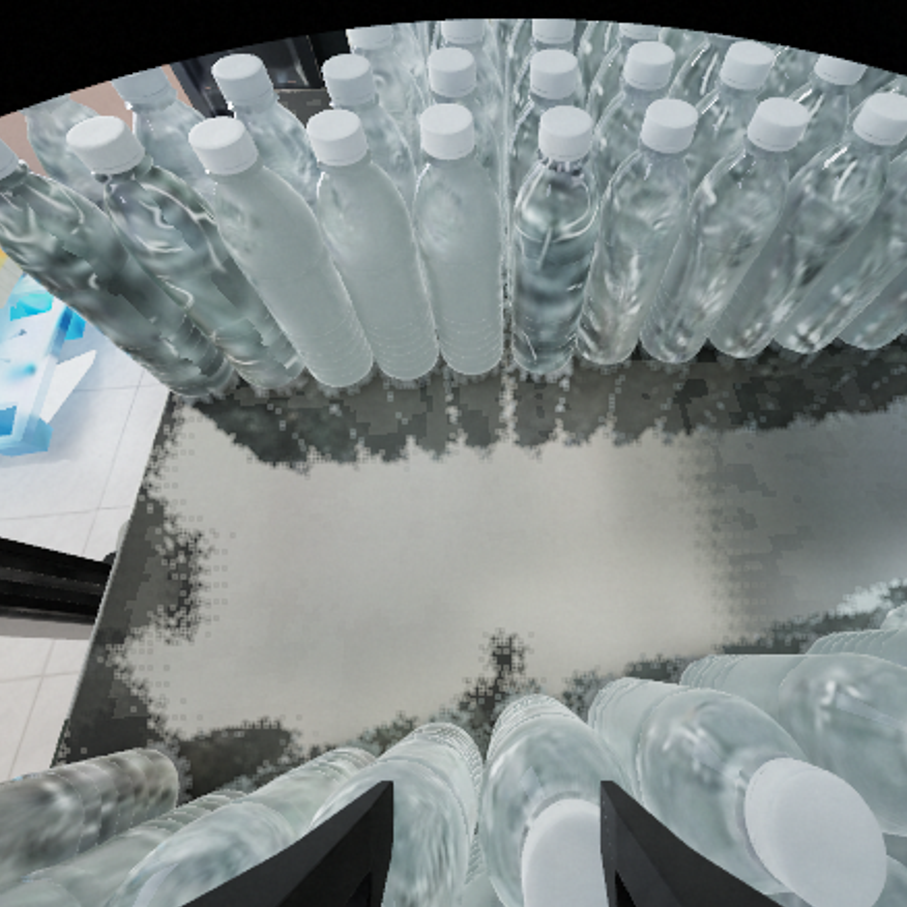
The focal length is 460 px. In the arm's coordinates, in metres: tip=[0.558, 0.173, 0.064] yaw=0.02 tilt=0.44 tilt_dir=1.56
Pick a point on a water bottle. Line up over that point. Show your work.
Water bottle: pixel (475, 222)
Spot straight below the gripper: (501, 747)
Gap right in the image ≈ -0.020 m
Gap up in the image ≈ 0.260 m
Image right, in the arm's axes = (cos(yaw), sin(yaw)) = (cos(0.02), sin(0.02)) = (1.000, 0.020)
Image up, in the arm's axes = (-sin(yaw), cos(yaw)) = (-0.020, 1.000)
Move = gap right × image right + gap up × image up = -0.020 × (1.000, 0.020) + 0.260 × (-0.020, 1.000) = (-0.025, 0.260) m
New position = tip + move = (0.558, 0.173) + (-0.025, 0.260) = (0.533, 0.433) m
Distance to move = √((-0.025)² + 0.260²) = 0.261 m
Lined up to begin with (within 0.02 m)? 0.261 ≥ 0.02, so no
